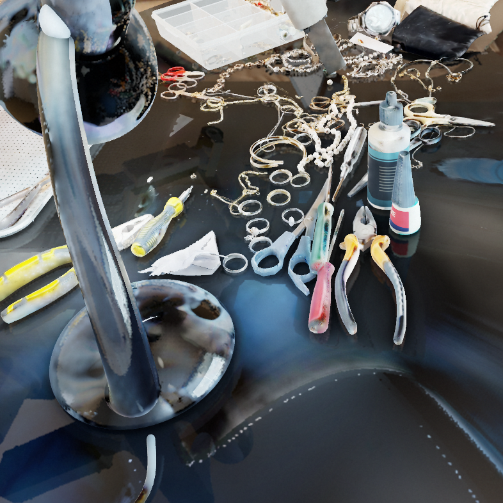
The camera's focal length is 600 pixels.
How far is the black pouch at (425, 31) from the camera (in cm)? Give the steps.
True size ≈ 11.6 cm
Edge pixels: (395, 27), (475, 39)
Size in pixels = √((475 − 395)² + (39 − 27)²) = 81 px
Distance from the camera = focal length × true size / size in pixels = 600 × 11.6 / 81 = 85.9 cm
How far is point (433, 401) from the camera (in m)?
0.438
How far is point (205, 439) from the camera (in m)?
0.435
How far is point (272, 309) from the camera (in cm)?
52.2
